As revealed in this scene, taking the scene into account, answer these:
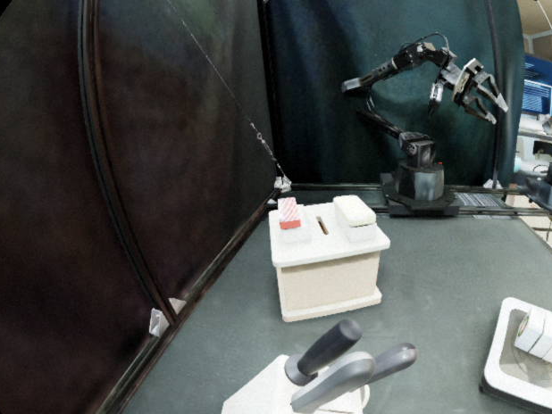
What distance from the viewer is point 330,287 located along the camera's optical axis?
309 mm

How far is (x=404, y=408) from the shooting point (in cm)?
16.6

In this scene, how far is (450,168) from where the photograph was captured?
26.35 inches

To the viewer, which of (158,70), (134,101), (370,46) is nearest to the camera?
(134,101)

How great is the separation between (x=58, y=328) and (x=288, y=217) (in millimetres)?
305

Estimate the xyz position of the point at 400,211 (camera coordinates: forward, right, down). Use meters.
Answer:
(0.526, 0.296, 0.010)

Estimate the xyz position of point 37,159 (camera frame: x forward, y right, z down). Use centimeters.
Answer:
(15.2, -23.2, -4.8)

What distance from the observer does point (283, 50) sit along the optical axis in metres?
0.654

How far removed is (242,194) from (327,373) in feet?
1.689

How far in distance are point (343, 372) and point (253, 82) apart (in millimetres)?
689

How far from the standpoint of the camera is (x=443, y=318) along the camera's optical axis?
0.260 meters

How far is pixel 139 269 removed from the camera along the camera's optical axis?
0.267m

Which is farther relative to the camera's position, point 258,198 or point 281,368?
point 258,198

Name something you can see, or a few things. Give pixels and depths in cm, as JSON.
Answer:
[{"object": "rice block", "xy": [365, 231], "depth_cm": 28.2}, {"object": "white stove", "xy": [506, 370], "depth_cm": 12.8}, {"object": "sharpening steel", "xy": [310, 364], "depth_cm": 11.3}]

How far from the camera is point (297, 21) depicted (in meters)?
0.596

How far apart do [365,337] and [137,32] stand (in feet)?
1.716

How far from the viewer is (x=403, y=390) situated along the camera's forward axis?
18.7cm

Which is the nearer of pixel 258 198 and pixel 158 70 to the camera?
pixel 158 70
